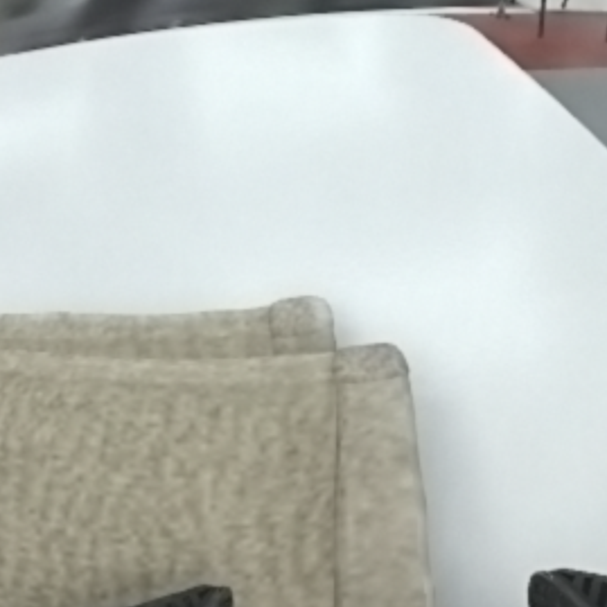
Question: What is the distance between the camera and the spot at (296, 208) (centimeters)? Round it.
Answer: 21 cm

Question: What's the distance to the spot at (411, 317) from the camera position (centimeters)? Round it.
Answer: 17 cm

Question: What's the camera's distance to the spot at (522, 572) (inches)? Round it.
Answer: 4 in

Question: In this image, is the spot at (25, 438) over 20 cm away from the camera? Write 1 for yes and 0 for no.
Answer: 0

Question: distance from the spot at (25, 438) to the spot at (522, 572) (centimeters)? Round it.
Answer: 12 cm

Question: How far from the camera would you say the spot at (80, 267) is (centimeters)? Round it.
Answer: 19 cm

